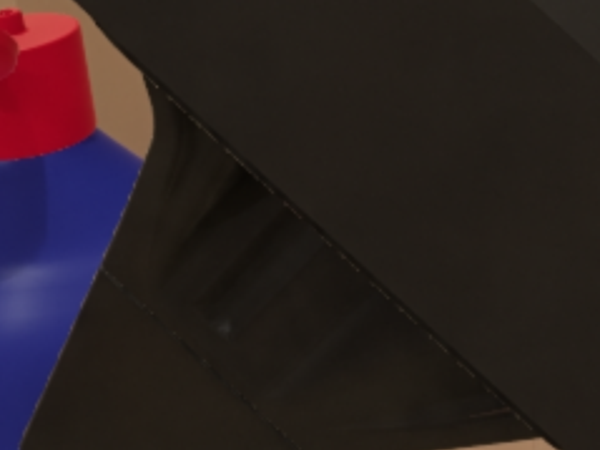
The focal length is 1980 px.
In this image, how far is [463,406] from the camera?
0.169 meters

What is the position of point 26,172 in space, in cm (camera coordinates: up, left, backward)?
(0.9, 4.9, -35.0)

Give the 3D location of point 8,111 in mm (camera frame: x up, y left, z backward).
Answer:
(20, 51, -346)

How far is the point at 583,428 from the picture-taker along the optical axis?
13.1cm

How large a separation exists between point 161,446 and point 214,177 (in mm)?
36

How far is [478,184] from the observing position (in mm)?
126

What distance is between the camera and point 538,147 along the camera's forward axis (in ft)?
0.406

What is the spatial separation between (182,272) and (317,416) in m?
0.018

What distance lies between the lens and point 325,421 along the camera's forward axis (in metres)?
0.180

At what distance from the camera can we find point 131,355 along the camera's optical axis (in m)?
0.189

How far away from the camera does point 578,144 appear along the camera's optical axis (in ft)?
0.403

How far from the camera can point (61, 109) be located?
350mm

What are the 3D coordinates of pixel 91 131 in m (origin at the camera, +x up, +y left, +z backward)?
(0.017, 0.038, -0.358)

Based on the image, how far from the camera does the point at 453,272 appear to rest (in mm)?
129

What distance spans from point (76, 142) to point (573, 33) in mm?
240
